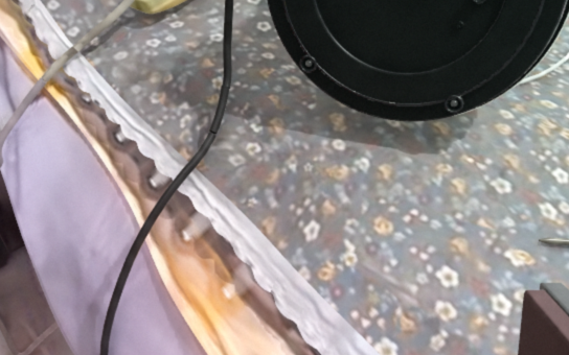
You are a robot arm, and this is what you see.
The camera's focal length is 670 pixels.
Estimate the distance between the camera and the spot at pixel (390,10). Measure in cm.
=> 42.5
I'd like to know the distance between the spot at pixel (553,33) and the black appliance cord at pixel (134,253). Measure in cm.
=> 31.1
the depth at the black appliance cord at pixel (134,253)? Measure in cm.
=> 47.4
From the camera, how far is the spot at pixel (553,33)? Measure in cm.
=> 40.3
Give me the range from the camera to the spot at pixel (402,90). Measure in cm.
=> 44.0
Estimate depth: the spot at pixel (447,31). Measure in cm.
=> 41.8
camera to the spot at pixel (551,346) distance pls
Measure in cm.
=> 9.7
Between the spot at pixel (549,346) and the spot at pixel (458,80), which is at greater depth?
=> spot at pixel (458,80)
